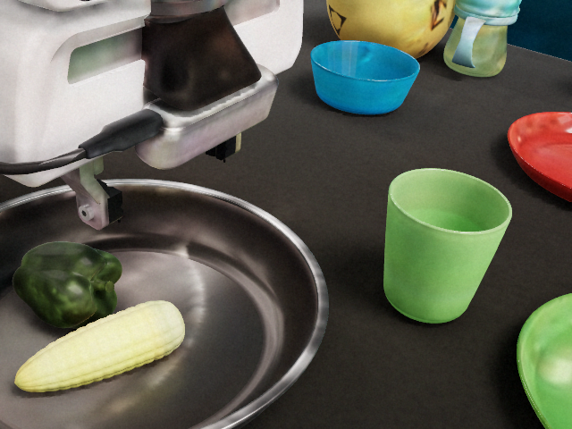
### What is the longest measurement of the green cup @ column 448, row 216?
Roughly 10.0 centimetres.

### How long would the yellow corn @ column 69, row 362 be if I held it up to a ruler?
Estimated 9.2 centimetres.

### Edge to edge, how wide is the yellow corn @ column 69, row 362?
Somewhere near 3.1 centimetres.

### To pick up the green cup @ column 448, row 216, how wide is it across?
That'd be about 6.7 centimetres.

